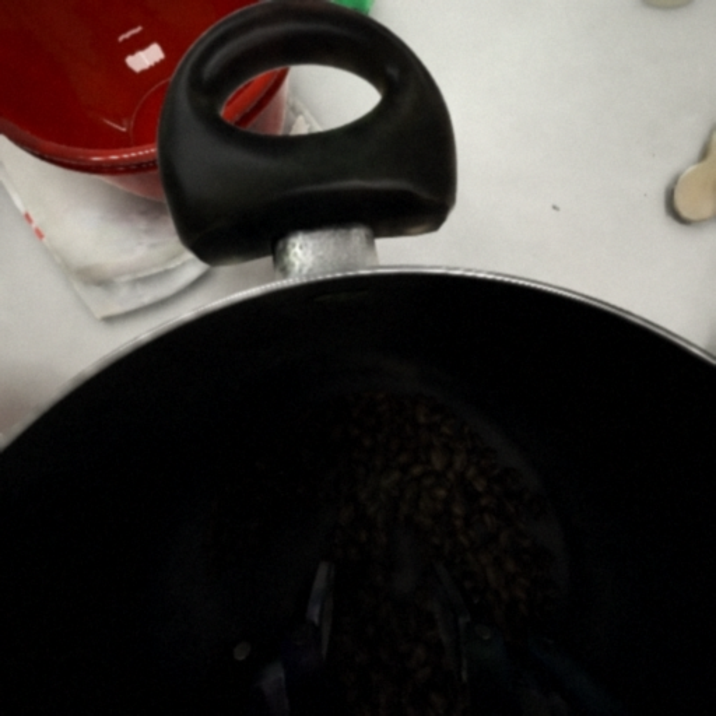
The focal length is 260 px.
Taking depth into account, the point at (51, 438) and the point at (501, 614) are 21 cm apart.
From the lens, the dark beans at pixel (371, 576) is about 14 cm away.
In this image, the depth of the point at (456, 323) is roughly 9 cm.
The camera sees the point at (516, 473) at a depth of 15 cm.
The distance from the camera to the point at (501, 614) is 14 cm.
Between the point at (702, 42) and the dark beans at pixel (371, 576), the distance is 44 cm.
